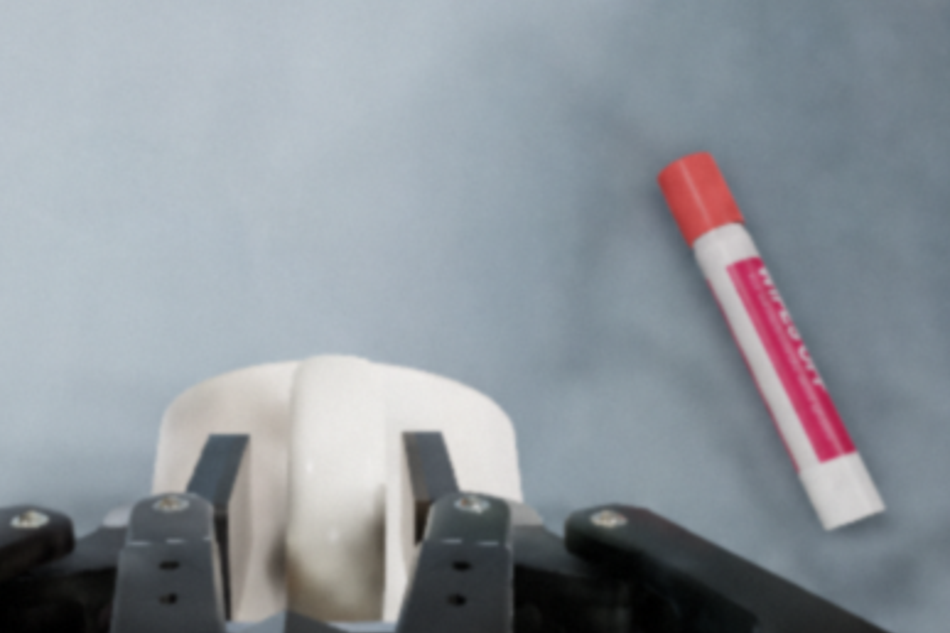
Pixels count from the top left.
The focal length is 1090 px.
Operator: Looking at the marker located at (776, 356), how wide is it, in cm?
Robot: 1.6 cm.
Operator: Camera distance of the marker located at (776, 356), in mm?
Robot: 313 mm.
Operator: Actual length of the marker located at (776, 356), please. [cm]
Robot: 9.0 cm.
